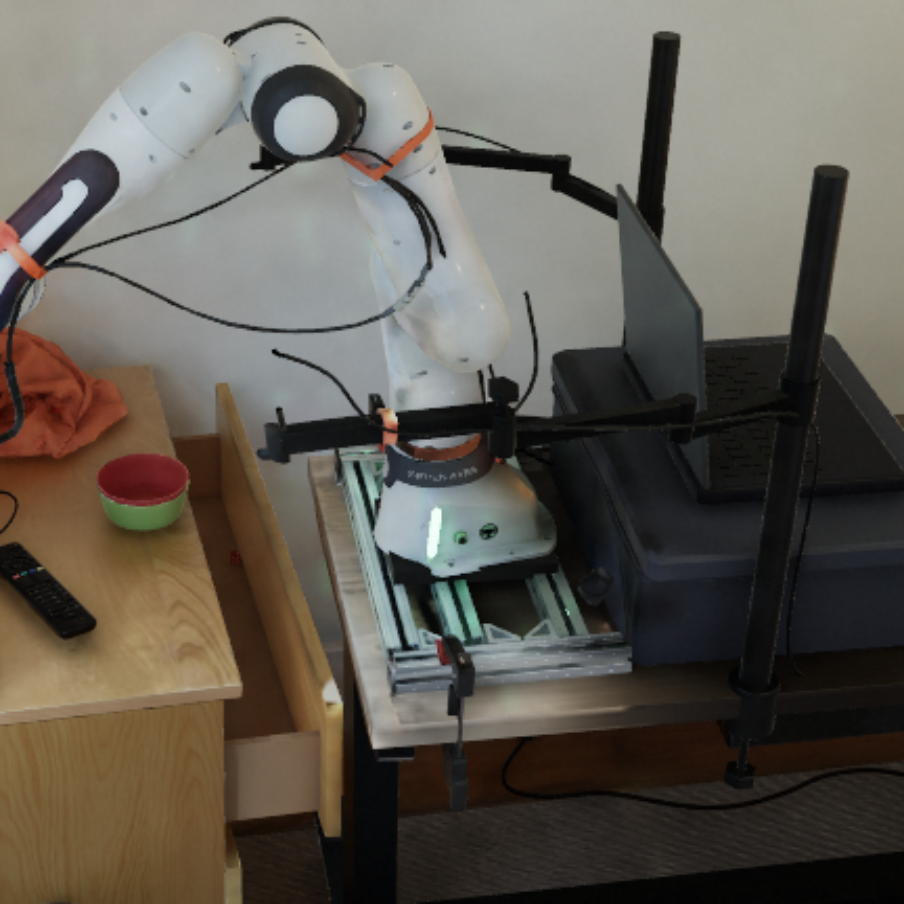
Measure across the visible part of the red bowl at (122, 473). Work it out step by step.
Real size ≈ 11.8 cm
Edge pixels: (96, 480), (188, 480)
Size in pixels = 188 - 96 = 92 px
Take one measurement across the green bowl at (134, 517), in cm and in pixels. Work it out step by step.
Real size ≈ 10.1 cm
Edge pixels: (104, 511), (184, 504)
Size in pixels = sqrt((184 - 104)^2 + (511 - 504)^2) = 80 px
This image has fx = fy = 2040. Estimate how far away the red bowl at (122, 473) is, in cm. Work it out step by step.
Distance = focal length * real size / size in pixels = 2040 * 11.8 / 92 = 261.7 cm
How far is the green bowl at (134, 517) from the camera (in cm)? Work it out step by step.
Distance = focal length * real size / size in pixels = 2040 * 10.1 / 80 = 257.6 cm
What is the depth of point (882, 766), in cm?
340.9
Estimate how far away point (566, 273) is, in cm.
314.1
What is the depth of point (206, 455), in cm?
306.6
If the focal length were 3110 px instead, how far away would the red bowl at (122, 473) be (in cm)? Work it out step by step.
Distance = focal length * real size / size in pixels = 3110 * 11.8 / 92 = 398.9 cm
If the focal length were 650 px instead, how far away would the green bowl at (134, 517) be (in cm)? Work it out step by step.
Distance = focal length * real size / size in pixels = 650 * 10.1 / 80 = 82.1 cm
